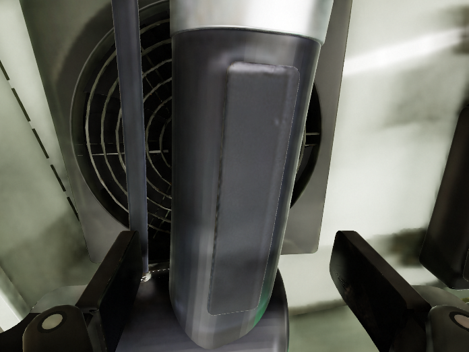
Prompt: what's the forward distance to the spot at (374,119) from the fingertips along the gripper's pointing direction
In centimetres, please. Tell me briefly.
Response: I'd say 3cm.

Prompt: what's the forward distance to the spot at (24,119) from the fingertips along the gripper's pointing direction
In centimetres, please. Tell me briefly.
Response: I'd say 3cm.

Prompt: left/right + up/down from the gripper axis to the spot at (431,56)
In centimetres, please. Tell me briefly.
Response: The gripper should go 9cm right and 7cm up.

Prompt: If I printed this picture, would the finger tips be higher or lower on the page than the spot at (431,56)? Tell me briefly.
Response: In the picture, the finger tips appear lower than the spot at (431,56).

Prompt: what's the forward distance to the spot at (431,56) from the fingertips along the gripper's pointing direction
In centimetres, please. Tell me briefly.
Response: I'd say 3cm.

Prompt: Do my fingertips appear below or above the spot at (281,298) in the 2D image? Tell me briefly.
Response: The fingertips appear above the spot at (281,298) in the 2D image.

